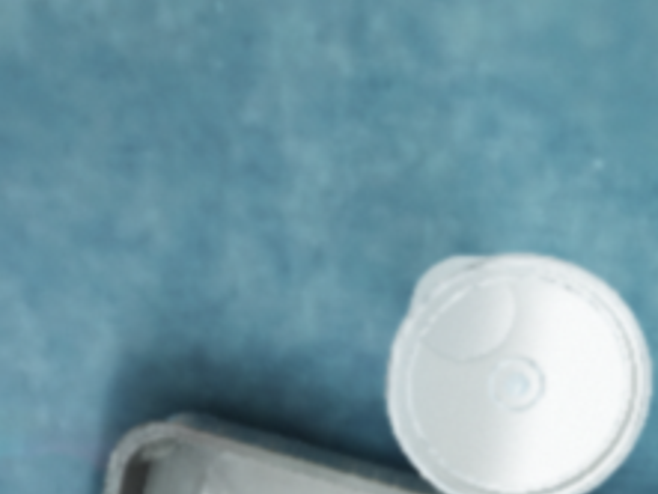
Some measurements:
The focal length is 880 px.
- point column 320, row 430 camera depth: 346 mm
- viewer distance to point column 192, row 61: 341 mm
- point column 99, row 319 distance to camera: 349 mm
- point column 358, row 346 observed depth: 343 mm
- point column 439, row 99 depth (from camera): 336 mm
